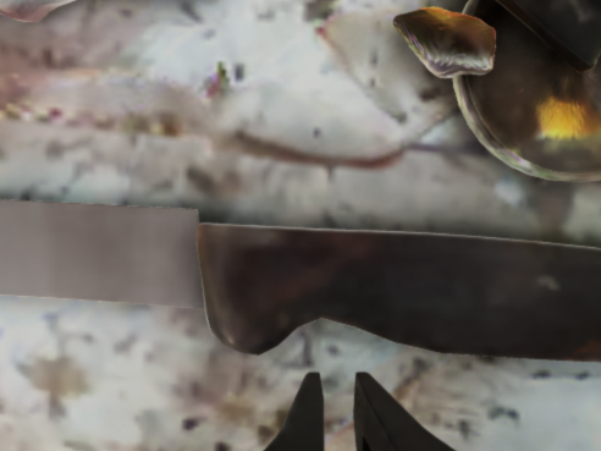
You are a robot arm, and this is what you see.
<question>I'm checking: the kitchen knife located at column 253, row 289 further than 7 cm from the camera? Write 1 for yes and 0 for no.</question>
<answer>1</answer>
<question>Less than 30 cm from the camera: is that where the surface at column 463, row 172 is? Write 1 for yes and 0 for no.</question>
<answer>1</answer>
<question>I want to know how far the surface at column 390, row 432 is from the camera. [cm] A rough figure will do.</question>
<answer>8 cm</answer>
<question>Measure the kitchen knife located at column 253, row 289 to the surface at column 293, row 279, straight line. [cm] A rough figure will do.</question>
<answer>1 cm</answer>
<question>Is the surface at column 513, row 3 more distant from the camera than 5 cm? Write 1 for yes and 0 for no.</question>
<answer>1</answer>
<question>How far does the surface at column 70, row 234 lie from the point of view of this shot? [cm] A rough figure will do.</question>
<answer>14 cm</answer>
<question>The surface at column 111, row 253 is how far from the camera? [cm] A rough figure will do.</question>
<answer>14 cm</answer>
